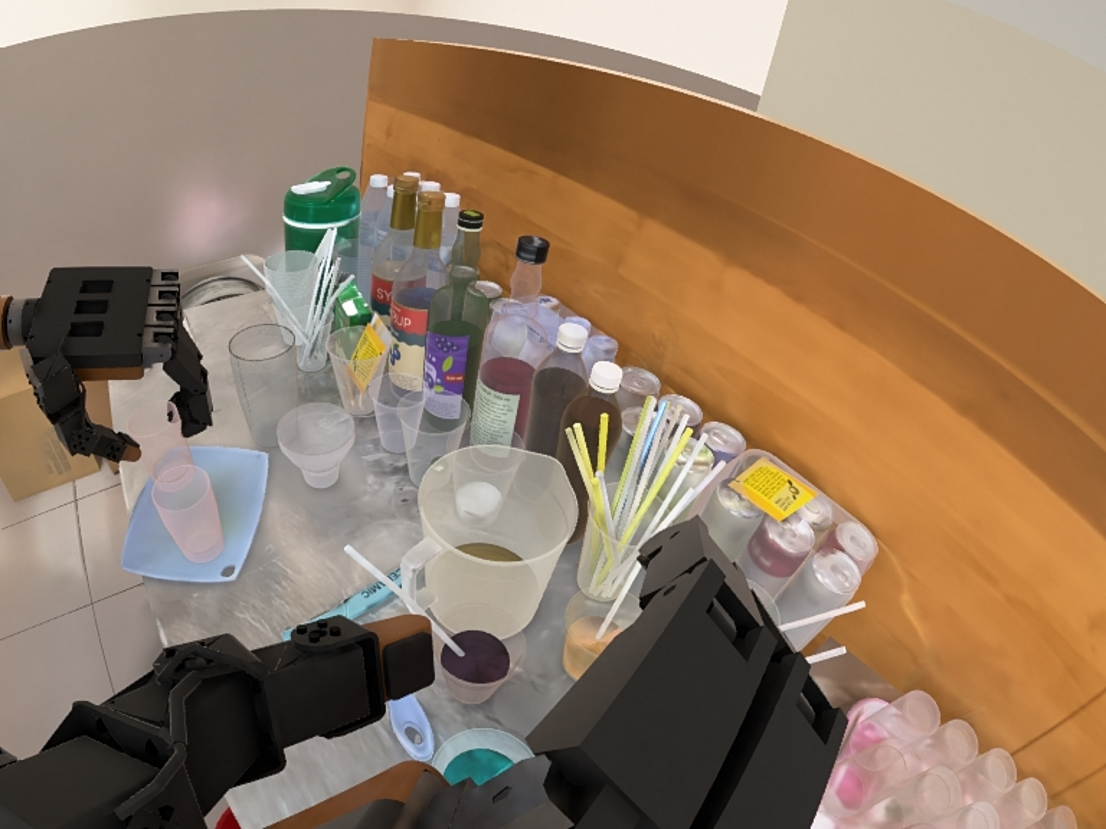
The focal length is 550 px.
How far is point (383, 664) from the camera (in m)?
0.167
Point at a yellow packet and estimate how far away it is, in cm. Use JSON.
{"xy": [772, 498], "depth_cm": 48.8}
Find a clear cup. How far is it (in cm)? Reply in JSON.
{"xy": [254, 369], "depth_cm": 53.7}
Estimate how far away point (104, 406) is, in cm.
121.4
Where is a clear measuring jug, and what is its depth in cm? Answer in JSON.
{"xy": [529, 498], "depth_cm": 51.8}
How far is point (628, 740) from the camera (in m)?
0.072
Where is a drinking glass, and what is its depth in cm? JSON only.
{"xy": [199, 511], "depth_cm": 42.6}
